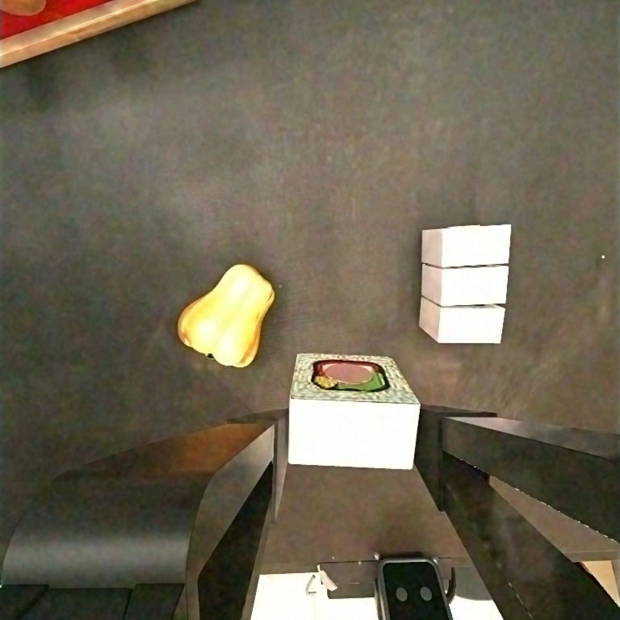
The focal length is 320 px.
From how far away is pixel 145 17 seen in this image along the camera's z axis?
186mm

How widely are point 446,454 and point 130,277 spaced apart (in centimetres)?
21.8

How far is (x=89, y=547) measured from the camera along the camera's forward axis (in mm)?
35

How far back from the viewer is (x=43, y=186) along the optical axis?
210 mm

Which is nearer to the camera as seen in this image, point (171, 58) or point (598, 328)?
point (171, 58)

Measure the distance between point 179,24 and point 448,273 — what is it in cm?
21.2

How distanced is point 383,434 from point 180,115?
0.703 feet

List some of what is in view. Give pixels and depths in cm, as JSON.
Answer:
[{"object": "yellow bell pepper", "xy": [238, 314], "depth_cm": 18.5}]

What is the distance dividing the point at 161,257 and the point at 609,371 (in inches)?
12.77

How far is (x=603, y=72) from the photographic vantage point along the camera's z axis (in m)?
0.189

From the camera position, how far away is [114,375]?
0.781ft

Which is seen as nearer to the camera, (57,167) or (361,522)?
(57,167)

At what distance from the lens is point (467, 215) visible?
0.682ft

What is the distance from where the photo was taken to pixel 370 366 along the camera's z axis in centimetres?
11.4

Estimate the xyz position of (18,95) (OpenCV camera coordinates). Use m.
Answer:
(-0.179, -0.132, 0.198)

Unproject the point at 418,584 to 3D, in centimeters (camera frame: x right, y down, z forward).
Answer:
(8.3, 20.9, 24.5)

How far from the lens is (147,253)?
0.218 m

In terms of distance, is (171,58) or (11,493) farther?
(11,493)
